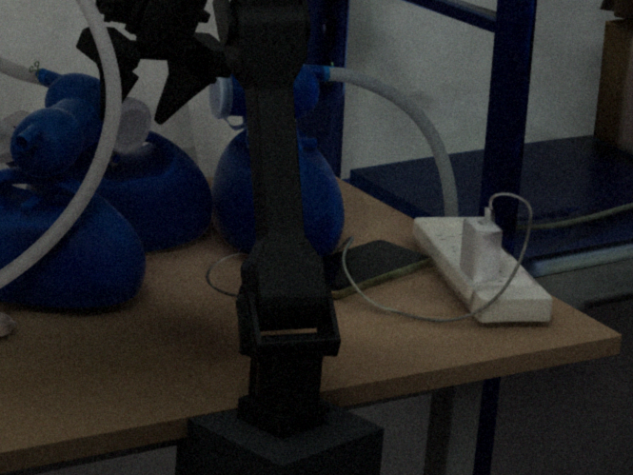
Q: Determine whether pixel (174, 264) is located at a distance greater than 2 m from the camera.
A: yes
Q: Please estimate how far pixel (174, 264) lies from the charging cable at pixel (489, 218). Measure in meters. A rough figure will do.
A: about 0.4 m
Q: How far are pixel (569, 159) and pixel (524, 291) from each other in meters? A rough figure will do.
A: about 0.6 m
